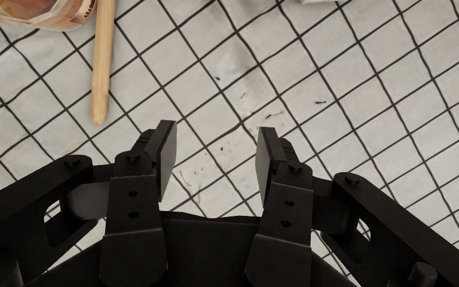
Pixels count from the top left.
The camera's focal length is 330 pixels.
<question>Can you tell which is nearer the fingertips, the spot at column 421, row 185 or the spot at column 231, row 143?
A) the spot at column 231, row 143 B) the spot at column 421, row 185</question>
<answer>A</answer>
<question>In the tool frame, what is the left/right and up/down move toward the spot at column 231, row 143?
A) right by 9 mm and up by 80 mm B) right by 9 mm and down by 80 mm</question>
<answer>B</answer>
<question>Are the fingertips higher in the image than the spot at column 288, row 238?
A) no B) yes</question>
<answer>B</answer>
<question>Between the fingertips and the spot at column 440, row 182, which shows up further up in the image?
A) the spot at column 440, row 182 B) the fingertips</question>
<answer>B</answer>
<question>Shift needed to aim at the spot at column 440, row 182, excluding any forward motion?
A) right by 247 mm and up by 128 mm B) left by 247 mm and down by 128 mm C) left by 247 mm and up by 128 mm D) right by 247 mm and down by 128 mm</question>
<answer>D</answer>
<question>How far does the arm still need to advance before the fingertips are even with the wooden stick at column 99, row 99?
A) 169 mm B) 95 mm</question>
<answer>A</answer>
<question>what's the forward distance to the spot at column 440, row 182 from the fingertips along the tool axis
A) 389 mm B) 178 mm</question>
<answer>B</answer>
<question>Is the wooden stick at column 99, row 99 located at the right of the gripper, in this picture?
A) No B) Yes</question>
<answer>A</answer>
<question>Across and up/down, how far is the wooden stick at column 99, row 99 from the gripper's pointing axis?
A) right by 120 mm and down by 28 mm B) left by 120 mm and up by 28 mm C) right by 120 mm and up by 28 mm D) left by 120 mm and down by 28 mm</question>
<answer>D</answer>
